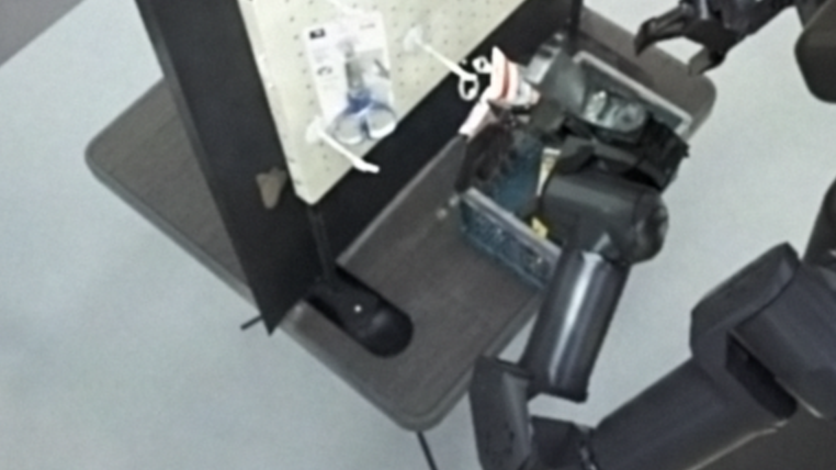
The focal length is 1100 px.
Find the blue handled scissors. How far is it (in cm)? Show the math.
Pixel: (346, 63)
Edges: (314, 80), (389, 65)
Apparent size = sqrt((389 - 314)^2 + (80 - 65)^2) = 76 px
True size ≈ 7.9 cm
Depth = focal length * true size / apparent size = 1100 * 7.9 / 76 = 114.3 cm
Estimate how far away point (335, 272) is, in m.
1.663
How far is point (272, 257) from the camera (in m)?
1.502
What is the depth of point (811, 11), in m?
1.340
